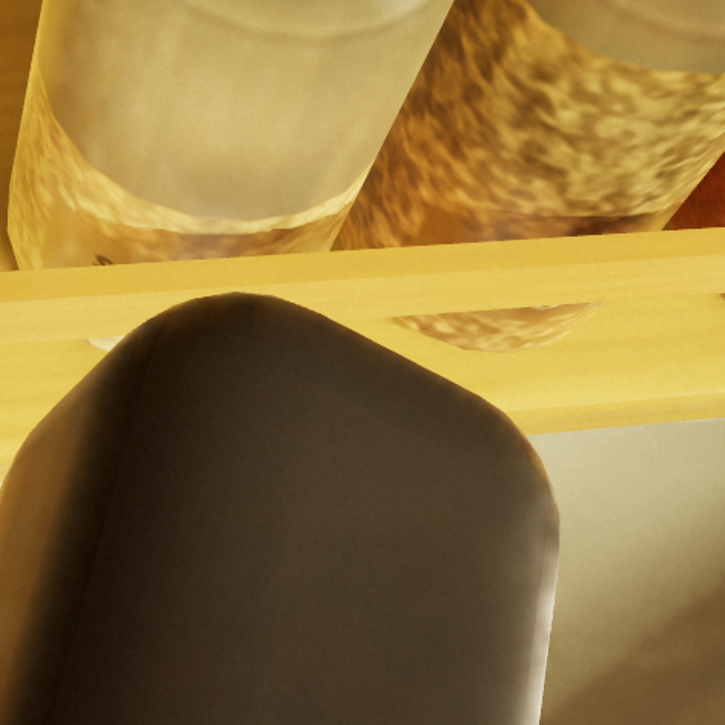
Determine whether the spot at pixel (269, 492) is positioned farther from the camera than the spot at pixel (146, 46). Answer yes or no.
No.

Report the depth value at the spot at pixel (218, 655). (Unit: mm)
104 millimeters.

Could you estimate how far the spot at pixel (160, 417) is from the camera? (Unit: mm)
112 millimeters.

Tell me how far into the scene the spot at pixel (192, 684) sits, measured from the camera. (Unit: mm)
103 millimeters.

I want to know how far the spot at pixel (208, 533) is from the camera. (Unit: mm)
107 millimeters.

Depth of the spot at pixel (372, 635) from the viewer? (Unit: mm)
109 millimeters.

